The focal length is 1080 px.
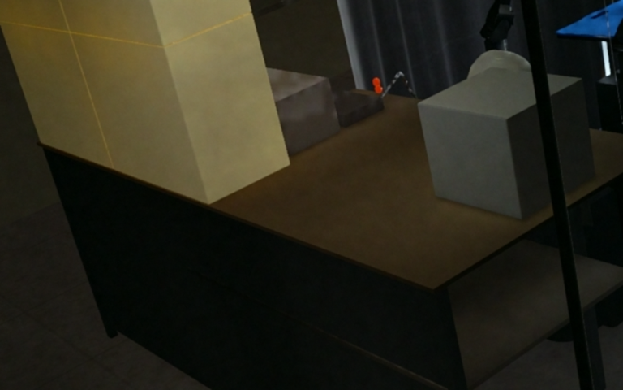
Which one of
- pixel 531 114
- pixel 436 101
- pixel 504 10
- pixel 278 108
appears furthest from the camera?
pixel 504 10

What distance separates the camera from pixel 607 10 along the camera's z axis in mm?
3545

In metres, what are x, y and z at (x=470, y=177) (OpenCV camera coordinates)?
(0.344, -0.038, 2.342)

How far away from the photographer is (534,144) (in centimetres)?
223.9

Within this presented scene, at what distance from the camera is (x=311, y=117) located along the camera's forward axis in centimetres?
294.9

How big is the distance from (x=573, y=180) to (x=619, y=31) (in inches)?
29.81

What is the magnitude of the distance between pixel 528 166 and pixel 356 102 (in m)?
0.941

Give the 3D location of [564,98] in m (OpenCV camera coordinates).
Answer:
(0.533, -0.202, 2.269)

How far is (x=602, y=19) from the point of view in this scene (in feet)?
11.352

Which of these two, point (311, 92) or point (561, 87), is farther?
point (311, 92)

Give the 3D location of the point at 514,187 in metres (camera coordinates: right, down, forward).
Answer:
(0.421, -0.016, 2.238)

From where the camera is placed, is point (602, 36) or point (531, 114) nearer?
point (531, 114)

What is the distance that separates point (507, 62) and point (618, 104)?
510 mm

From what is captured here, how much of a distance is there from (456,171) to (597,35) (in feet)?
3.938

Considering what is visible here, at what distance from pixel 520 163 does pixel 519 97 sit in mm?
150

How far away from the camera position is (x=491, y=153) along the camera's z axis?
225.3 centimetres

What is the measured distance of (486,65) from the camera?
2.615 m

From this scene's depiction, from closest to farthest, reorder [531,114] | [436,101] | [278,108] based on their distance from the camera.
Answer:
1. [531,114]
2. [436,101]
3. [278,108]

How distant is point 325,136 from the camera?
2989 mm

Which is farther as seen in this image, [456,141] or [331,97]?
[331,97]

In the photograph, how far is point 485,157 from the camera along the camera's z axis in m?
2.273

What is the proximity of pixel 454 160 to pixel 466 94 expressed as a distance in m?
0.146

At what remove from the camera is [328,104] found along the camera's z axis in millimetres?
2975
